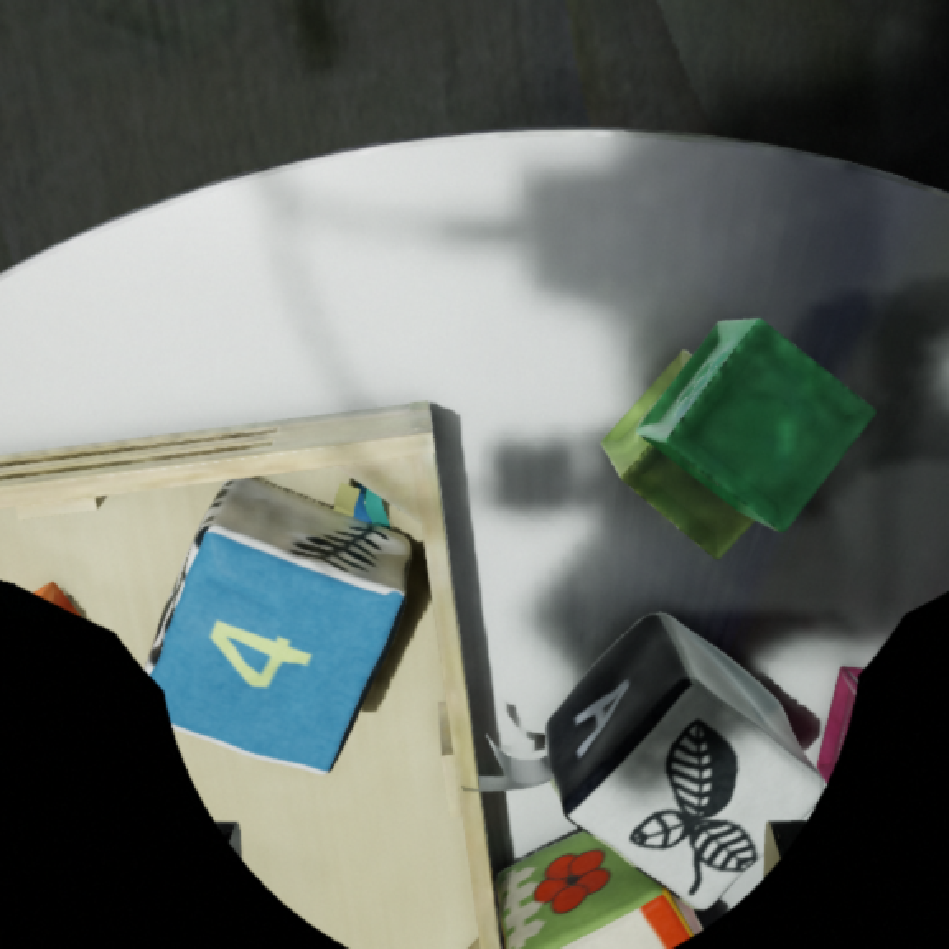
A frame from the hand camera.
How far is the green block at pixel (766, 388) from the end of the gripper fingers? -> About 272 mm
What's the z-distance of the square toy at pixel (317, 605) from the camera? -> About 456 mm
Please check if the fingers are aligned to the spot at pixel (607, 439) within 30 mm. -> No
How much further along its pointing direction must the tool tip go to reach the level of the spot at pixel (516, 818)? -> About 358 mm
remaining TCP advance to the spot at pixel (607, 439)? -> About 349 mm
